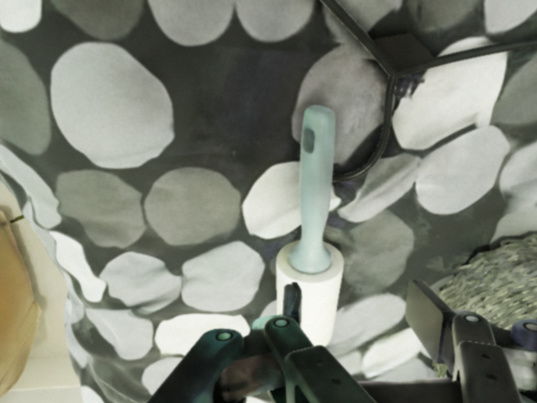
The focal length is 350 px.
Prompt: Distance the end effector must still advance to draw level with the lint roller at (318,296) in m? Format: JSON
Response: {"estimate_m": 0.126}

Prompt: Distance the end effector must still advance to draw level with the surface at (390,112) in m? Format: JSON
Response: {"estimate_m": 0.117}

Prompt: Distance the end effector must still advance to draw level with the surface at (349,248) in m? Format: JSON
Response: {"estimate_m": 0.176}

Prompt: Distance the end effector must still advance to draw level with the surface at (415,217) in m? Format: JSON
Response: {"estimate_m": 0.166}

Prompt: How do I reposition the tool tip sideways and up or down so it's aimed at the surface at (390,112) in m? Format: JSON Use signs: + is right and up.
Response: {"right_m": 0.046, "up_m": 0.094}

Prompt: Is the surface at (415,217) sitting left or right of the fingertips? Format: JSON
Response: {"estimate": "right"}

